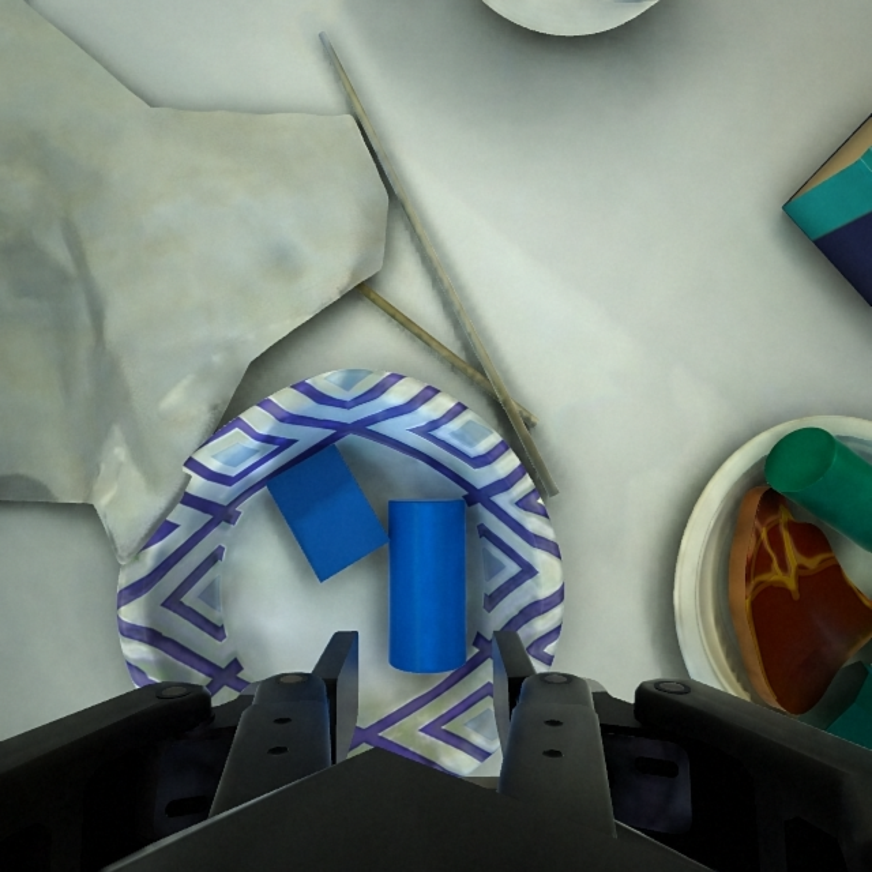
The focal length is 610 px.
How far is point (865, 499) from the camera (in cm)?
23.4
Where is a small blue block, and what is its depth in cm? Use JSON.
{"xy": [300, 491], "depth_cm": 22.3}
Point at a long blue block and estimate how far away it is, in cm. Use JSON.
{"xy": [432, 534], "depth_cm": 21.6}
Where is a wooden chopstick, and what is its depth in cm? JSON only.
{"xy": [353, 98], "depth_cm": 24.9}
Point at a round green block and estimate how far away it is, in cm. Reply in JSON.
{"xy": [820, 468], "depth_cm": 22.9}
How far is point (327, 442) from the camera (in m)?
0.229
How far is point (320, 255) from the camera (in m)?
0.234
